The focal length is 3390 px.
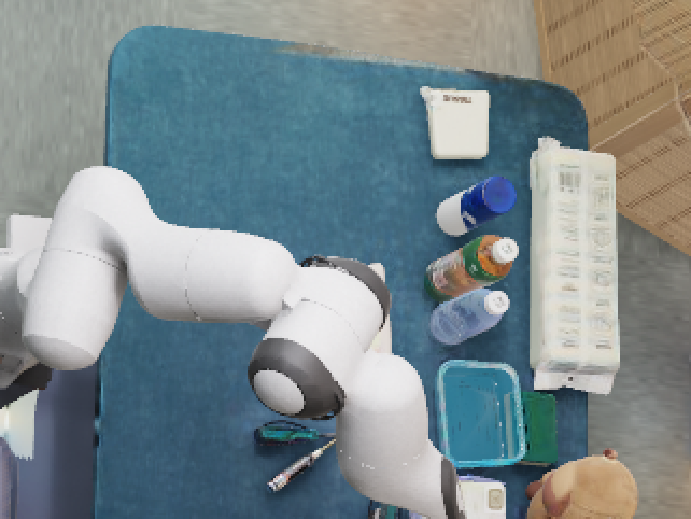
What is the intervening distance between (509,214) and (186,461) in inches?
23.69

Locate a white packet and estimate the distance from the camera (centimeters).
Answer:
[453, 123], 468.7 centimeters

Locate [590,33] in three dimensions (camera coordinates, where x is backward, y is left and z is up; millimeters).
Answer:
(-5406, -391, 360)

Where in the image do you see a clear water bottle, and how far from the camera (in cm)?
[463,315], 453.6 cm

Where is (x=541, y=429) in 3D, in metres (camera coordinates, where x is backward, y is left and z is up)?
(-4.635, -0.268, -0.232)

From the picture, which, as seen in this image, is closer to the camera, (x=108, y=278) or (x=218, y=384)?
(x=108, y=278)

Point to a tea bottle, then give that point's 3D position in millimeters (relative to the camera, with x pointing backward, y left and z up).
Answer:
(442, 287), at (-4599, -131, -38)

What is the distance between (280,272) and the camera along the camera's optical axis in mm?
3925

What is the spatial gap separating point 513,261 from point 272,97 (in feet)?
1.344

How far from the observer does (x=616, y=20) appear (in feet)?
17.452

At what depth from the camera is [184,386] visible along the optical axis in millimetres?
4487

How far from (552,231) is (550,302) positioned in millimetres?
100

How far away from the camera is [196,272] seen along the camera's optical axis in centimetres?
394.2

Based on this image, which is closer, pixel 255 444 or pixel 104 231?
pixel 104 231

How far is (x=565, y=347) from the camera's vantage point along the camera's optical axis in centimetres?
463.5

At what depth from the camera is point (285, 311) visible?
394.6cm

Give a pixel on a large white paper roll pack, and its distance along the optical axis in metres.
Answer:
[565,289], 4.652 metres

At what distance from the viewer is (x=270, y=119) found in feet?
15.125

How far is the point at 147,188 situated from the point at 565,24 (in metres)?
1.185

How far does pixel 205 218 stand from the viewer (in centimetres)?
454.6
